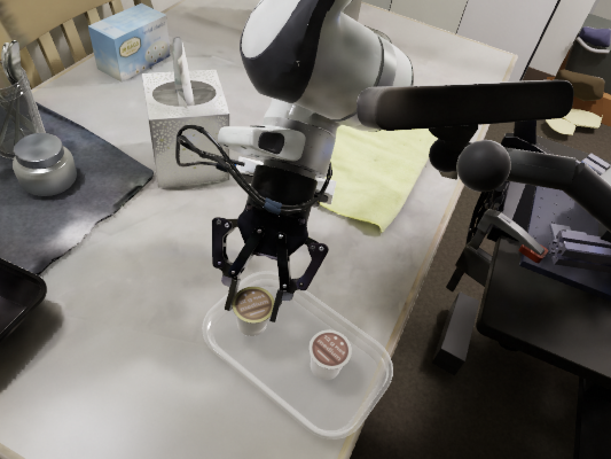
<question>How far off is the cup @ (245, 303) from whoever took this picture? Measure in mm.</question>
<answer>~607 mm</answer>
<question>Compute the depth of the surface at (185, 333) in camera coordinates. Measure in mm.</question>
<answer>~645 mm</answer>
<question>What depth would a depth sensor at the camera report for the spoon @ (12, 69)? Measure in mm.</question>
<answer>~719 mm</answer>
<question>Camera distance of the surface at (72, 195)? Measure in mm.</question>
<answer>~763 mm</answer>
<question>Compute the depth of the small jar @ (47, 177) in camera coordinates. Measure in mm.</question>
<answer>~729 mm</answer>
